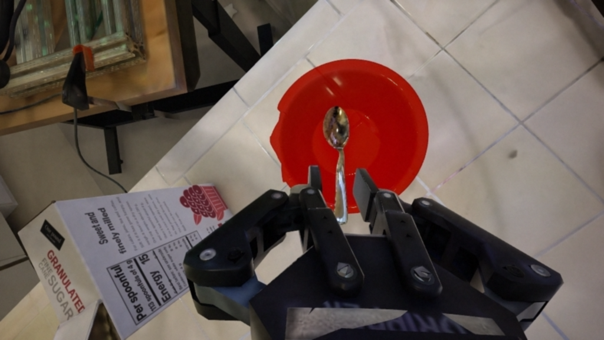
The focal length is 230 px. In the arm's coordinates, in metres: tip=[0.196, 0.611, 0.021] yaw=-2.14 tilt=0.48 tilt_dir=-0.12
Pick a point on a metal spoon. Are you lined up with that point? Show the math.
Metal spoon: at (340, 124)
Going straight down, the gripper lands at: (339, 176)
Gap right in the picture ~ -0.004 m
Gap up in the picture ~ 0.058 m
Picture right, in the arm's axes = (cos(yaw), sin(yaw)) = (cos(-2.14), sin(-2.14)) = (-0.539, -0.842)
Picture up, in the arm's axes = (-sin(yaw), cos(yaw)) = (0.842, -0.539)
Move = gap right * picture right + gap up * picture up = -0.004 * (-0.539, -0.842) + 0.058 * (0.842, -0.539) = (0.051, -0.028) m
Goal = tip + move = (0.196, 0.611) + (0.051, -0.028) = (0.247, 0.583) m
Length of the move = sqrt(0.051**2 + (-0.028)**2) = 0.058 m
Lined up (within 0.02 m)? 0.058 >= 0.02, so no
